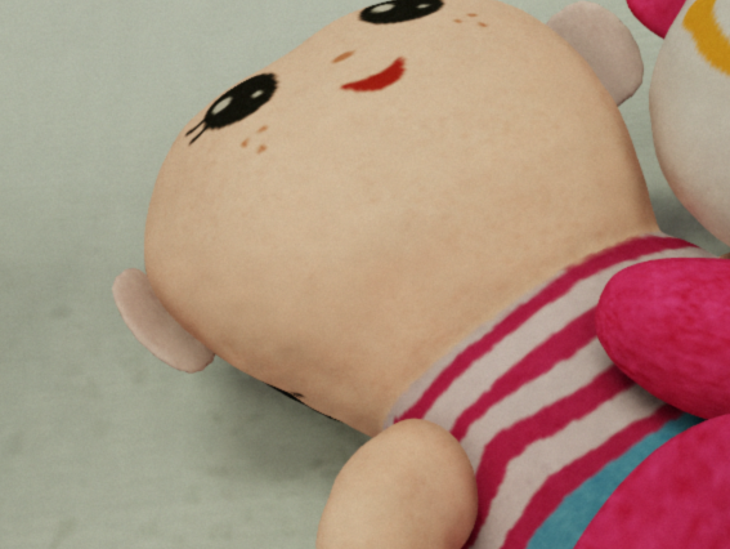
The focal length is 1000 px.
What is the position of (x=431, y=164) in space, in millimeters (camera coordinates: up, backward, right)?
(21, -193, 12)

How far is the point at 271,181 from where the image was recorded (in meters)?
0.195

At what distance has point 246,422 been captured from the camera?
0.265 m

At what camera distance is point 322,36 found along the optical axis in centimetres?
22.5

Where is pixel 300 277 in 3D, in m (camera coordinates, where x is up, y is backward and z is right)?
(-0.001, -0.191, -0.013)

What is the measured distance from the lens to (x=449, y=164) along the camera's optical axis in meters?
0.193

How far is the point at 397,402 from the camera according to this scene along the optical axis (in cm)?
20.0

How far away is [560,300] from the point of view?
192mm

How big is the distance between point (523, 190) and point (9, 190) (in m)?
0.196

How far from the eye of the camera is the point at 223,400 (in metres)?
0.270

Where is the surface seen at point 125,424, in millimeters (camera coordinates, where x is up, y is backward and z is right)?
(-41, -266, -65)

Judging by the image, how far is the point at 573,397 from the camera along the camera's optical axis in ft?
0.595

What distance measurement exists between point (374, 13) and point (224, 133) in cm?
4.9

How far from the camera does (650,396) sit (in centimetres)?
17.9

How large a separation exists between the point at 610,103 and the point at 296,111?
6.9 centimetres
